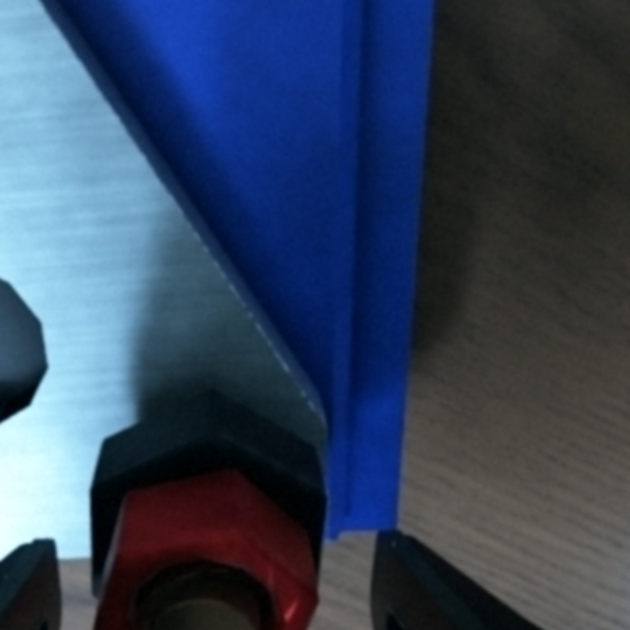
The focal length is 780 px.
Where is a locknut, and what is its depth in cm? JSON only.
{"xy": [194, 515], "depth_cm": 11.0}
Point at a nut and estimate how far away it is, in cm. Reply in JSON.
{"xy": [207, 421], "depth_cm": 12.2}
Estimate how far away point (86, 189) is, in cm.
12.8
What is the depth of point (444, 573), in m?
0.103
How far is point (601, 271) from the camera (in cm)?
21.1
